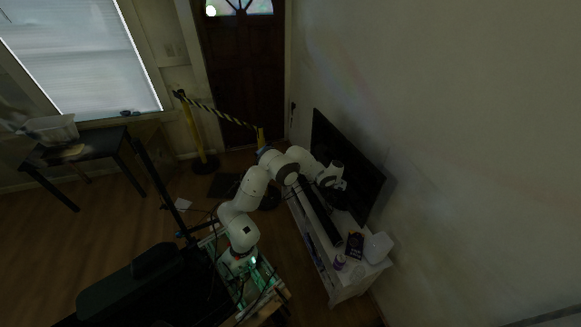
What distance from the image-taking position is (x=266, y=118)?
292.8 centimetres

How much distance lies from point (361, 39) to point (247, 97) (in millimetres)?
1667

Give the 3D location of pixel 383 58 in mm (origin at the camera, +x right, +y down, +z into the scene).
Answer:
(498, -561, 1142)

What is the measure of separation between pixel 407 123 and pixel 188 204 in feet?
7.505

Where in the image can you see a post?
[205, 163]

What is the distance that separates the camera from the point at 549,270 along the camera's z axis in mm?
672

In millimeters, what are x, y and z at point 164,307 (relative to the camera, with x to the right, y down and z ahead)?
(-624, 714, 1059)

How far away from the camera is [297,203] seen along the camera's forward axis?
202.2 cm

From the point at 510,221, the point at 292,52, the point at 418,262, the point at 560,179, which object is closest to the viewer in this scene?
the point at 560,179

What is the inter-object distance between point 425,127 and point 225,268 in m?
1.198

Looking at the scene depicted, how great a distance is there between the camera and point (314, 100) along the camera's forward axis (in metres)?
2.087

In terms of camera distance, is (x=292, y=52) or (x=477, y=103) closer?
(x=477, y=103)

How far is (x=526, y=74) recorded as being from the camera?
0.631m

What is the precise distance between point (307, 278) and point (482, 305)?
1260mm

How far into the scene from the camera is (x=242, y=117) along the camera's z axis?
2802mm

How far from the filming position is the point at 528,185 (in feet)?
2.225

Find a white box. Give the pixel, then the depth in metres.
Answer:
(372, 252), 1.269 metres

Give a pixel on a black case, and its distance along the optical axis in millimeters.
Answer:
(141,262), 1003 millimeters

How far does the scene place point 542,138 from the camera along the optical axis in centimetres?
62.7

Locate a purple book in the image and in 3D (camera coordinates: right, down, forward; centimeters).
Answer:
[351, 247], at (39.9, 54.7, 139.2)

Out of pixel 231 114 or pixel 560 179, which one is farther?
pixel 231 114

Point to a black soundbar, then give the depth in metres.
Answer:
(330, 232), 1.423 metres
